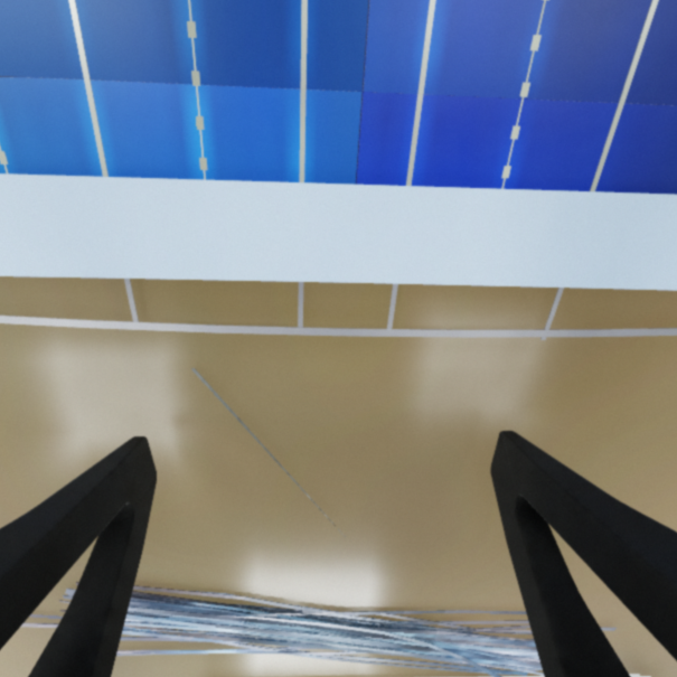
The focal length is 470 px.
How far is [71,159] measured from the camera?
8.5 cm

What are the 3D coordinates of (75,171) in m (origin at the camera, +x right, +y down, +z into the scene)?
(-0.048, -0.031, 0.086)

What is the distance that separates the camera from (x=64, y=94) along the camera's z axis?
79mm

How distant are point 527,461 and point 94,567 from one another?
3.58 inches

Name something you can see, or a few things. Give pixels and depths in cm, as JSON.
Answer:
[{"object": "white strip", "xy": [393, 243], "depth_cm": 9.4}]

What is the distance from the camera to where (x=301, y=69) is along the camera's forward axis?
0.079 m

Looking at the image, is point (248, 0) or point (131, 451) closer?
point (248, 0)

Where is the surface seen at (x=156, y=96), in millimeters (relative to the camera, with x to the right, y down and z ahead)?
(-31, -41, 80)

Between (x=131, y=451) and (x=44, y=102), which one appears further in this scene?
(x=131, y=451)

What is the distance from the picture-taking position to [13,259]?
0.093 meters

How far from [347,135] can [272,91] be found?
0.58 inches

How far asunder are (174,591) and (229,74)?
154 mm

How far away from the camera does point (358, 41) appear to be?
7.7 cm

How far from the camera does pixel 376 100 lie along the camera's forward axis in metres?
0.082

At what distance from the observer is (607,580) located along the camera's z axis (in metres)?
0.073

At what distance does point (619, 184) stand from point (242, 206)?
2.85 inches

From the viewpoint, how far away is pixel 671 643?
6.1 centimetres
